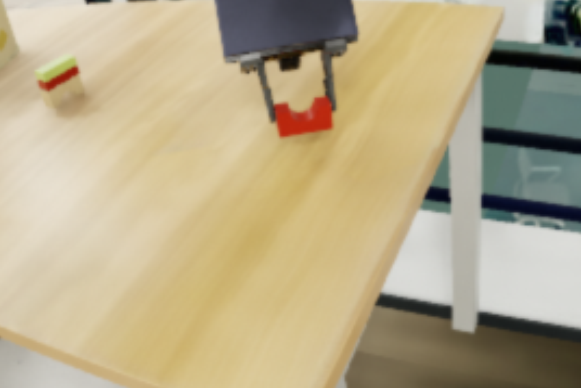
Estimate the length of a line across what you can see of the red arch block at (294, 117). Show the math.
Physical size ≈ 6.1 cm
Edge pixels: (275, 121), (331, 111)
Apparent size = √((331 - 275)² + (121 - 111)²) = 57 px
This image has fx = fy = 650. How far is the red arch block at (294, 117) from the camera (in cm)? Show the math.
Depth = focal length × physical size / apparent size = 650 × 6.1 / 57 = 69.6 cm
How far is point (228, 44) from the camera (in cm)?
66.9
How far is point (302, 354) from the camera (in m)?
0.496
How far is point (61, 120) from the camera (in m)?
0.869
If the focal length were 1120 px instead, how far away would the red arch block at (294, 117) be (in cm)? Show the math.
Depth = focal length × physical size / apparent size = 1120 × 6.1 / 57 = 119.9 cm
